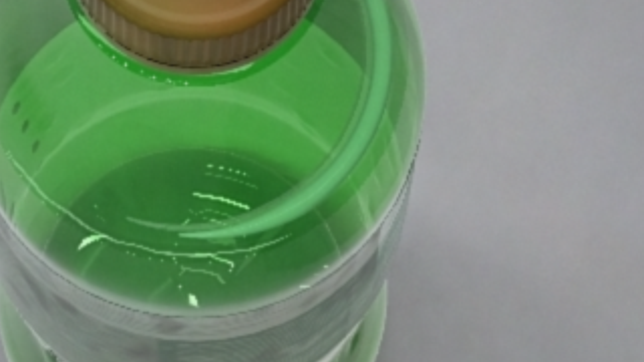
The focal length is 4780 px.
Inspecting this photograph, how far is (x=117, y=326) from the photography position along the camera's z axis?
0.649 meters

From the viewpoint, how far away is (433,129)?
80.3cm

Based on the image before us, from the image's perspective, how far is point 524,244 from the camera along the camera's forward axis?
79.9 centimetres

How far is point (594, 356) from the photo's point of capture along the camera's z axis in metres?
0.795

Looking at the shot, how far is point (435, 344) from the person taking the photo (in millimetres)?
795

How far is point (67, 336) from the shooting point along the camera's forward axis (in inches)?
26.50

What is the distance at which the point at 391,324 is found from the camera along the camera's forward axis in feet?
2.611
